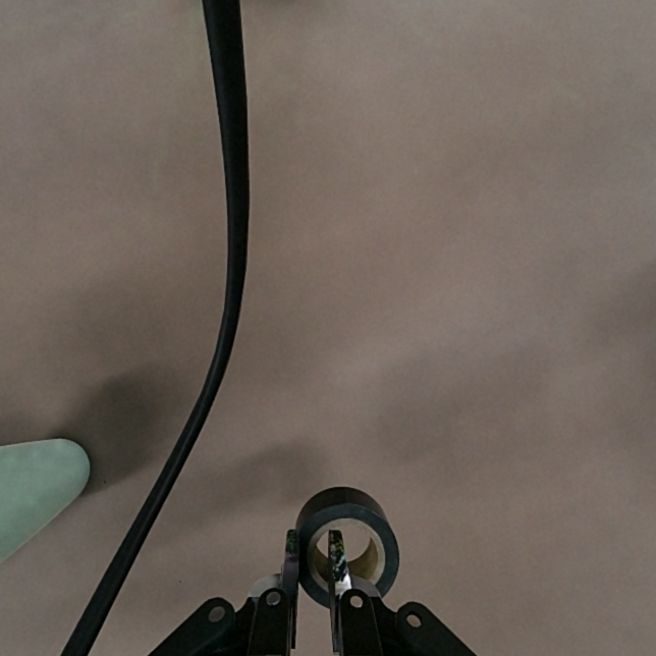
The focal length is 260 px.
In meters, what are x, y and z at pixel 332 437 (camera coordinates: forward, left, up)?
(0.228, -0.001, -0.094)

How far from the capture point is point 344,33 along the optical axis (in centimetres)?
26.3

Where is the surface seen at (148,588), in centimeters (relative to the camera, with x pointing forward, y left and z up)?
(20.8, 15.0, -21.3)

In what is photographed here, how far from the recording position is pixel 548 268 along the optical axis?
25.4 centimetres

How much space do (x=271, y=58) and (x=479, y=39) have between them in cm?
20.6

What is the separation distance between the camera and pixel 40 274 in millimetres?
224

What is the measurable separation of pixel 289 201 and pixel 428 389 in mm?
212

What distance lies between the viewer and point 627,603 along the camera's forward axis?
0.233 meters

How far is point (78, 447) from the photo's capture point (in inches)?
8.24

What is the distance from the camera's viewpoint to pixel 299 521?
140 mm

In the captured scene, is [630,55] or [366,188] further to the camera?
[630,55]

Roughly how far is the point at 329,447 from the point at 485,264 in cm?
21.5

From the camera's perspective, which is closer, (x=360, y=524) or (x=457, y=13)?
(x=360, y=524)

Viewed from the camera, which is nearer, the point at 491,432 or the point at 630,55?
the point at 491,432

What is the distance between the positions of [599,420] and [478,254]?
177mm

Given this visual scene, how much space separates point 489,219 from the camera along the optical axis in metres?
0.255

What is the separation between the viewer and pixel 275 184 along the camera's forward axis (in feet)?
0.803
